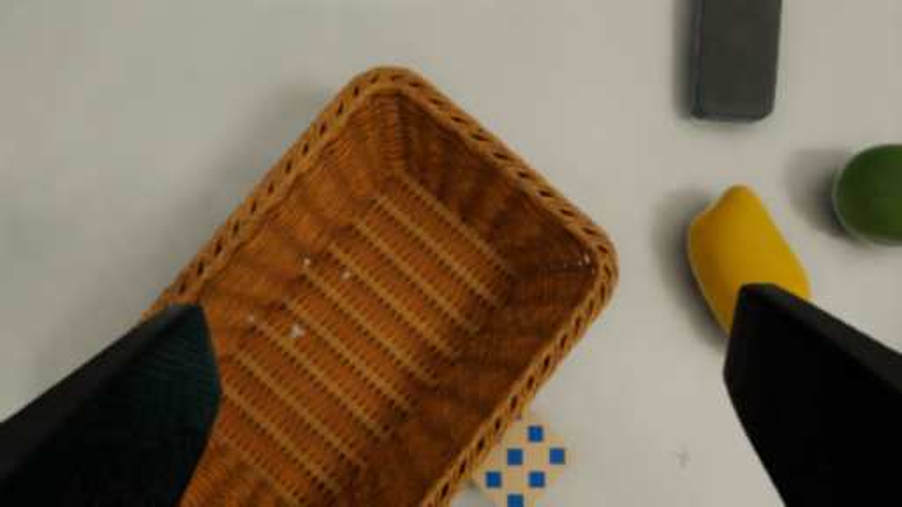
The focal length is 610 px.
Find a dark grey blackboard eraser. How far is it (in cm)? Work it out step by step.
Location: (742, 46)
Edge pixels: (694, 57), (778, 63)
Span in the image = sqrt((778 - 694)**2 + (63 - 57)**2) = 84 px
True span ~ 5.7 cm
Distance = focal length * true span / span in the image = 610 * 5.7 / 84 = 41.4 cm
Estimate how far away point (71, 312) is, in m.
0.423
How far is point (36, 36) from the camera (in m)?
0.442
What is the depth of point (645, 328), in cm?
43.5
